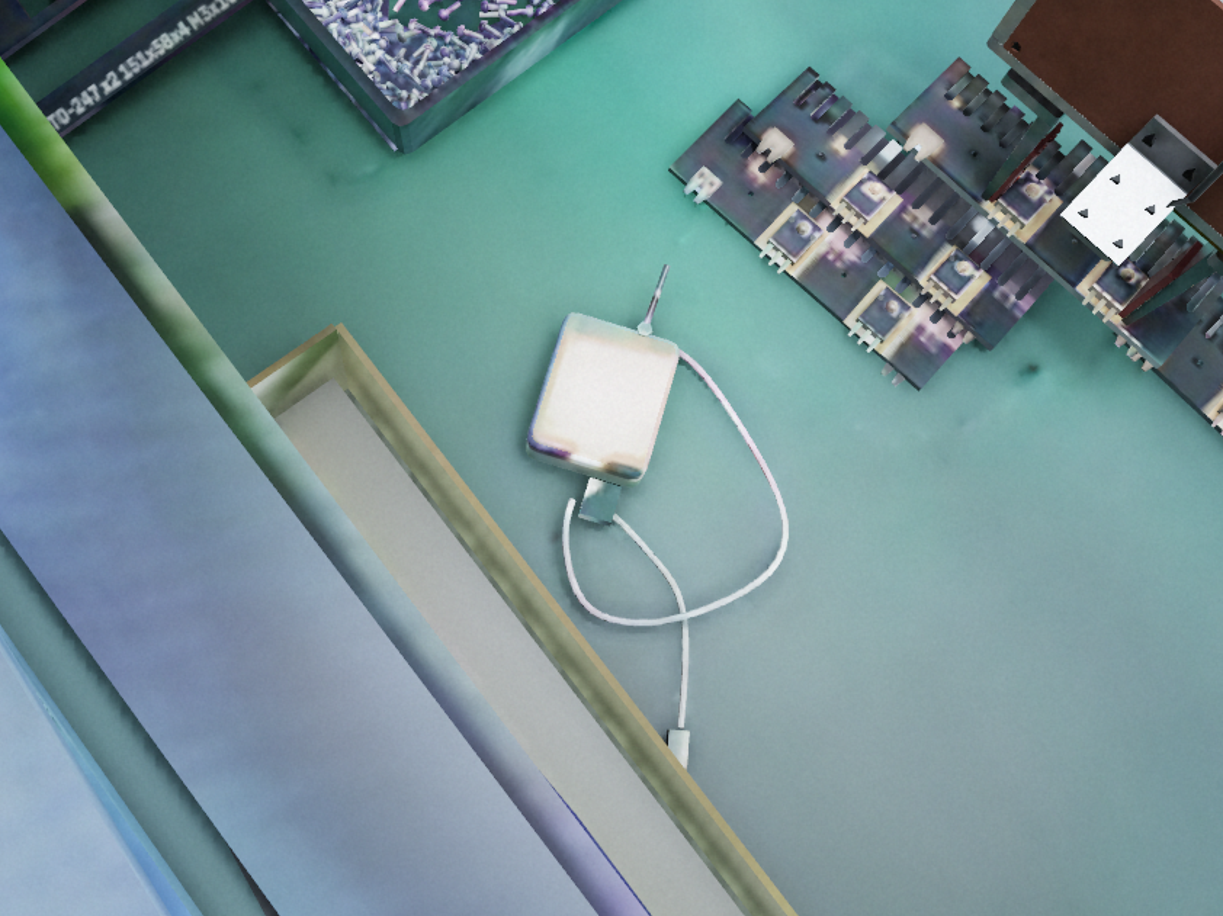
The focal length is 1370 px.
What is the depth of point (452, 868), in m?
0.261
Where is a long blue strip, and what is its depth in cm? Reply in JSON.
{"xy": [141, 462], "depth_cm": 27.3}
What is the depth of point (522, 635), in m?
0.539
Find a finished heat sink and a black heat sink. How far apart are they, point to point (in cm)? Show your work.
Finished heat sink: at (939, 228), depth ≈ 63.2 cm
Black heat sink: at (790, 222), depth ≈ 62.4 cm
Offset across the image ≈ 6.9 cm
Depth offset = 63.2 - 62.4 = 0.8 cm
Straight-line distance = √(offset across the image² + depth offset²) = √(6.9² + 0.8²) = 6.9 cm
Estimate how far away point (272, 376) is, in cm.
52.0
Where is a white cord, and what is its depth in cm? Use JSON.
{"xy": [692, 362], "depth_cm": 60.6}
